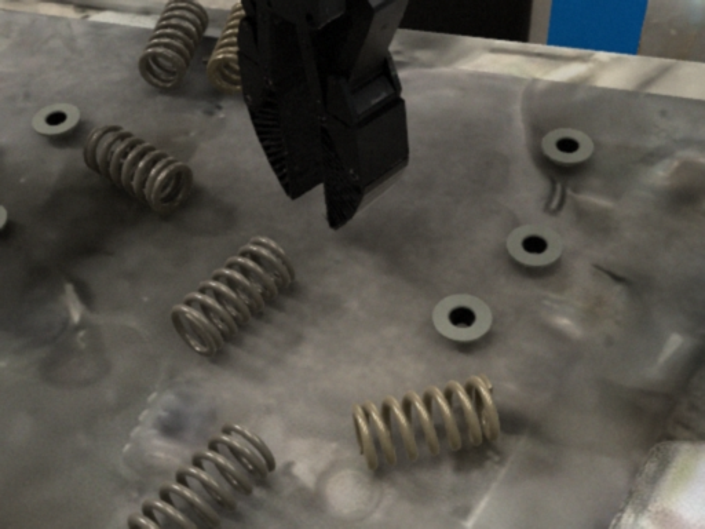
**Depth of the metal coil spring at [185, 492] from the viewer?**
0.34 meters.

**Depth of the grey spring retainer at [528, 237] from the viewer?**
0.43 meters.

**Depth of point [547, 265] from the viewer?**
0.42 meters.

